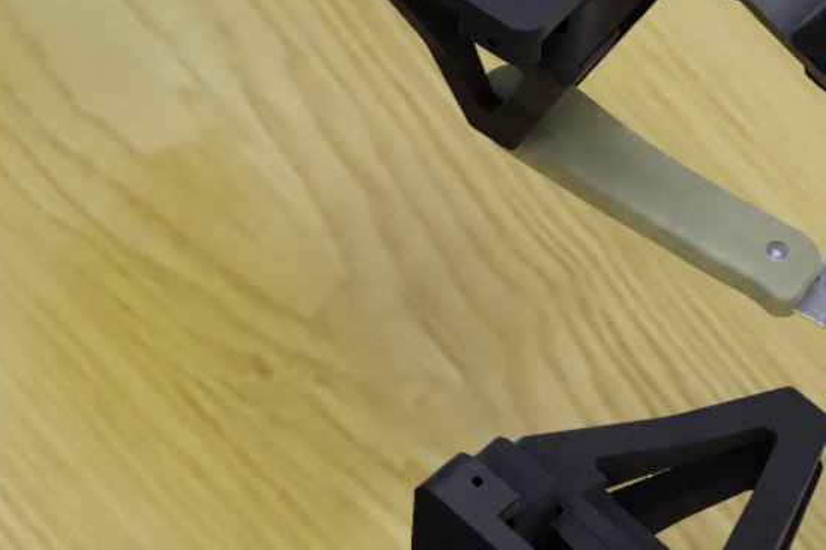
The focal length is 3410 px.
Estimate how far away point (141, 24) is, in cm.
104.5
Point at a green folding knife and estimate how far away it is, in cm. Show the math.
Position in the image: (587, 166)
Endpoints: (654, 243), (698, 174)
Span in the image = √((698 − 654)² + (243 − 174)²) = 82 px
Actual span ≈ 2.1 cm
Distance from the camera = focal length × actual span / span in the image = 3410 × 2.1 / 82 = 87.3 cm
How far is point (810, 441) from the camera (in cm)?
79.3
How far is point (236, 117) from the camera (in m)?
1.022
